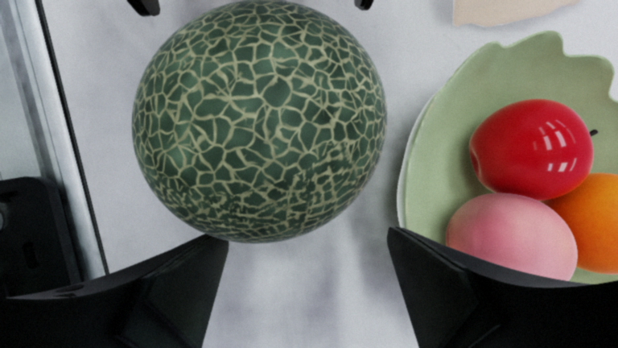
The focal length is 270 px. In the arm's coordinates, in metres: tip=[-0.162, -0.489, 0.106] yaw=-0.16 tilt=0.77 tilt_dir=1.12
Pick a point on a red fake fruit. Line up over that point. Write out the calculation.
Red fake fruit: at (525, 140)
Going straight down, the gripper lands at: (299, 220)
Offset right in the image ≈ 0.156 m
Offset up in the image ≈ 0.044 m
Image right, in the arm's axes = (cos(yaw), sin(yaw)) = (cos(-0.16), sin(-0.16)) = (0.987, -0.159)
Image up, in the arm's axes = (-sin(yaw), cos(yaw)) = (0.159, 0.987)
Move = offset right × image right + offset up × image up = 0.156 × (0.987, -0.159) + 0.044 × (0.159, 0.987) = (0.161, 0.019) m
Goal = tip + move = (-0.162, -0.489) + (0.161, 0.019) = (-0.001, -0.470) m
Distance to move = √(0.161² + 0.019²) = 0.162 m
Lined up before moving (within 0.02 m)? 0.162 ≥ 0.02, so no
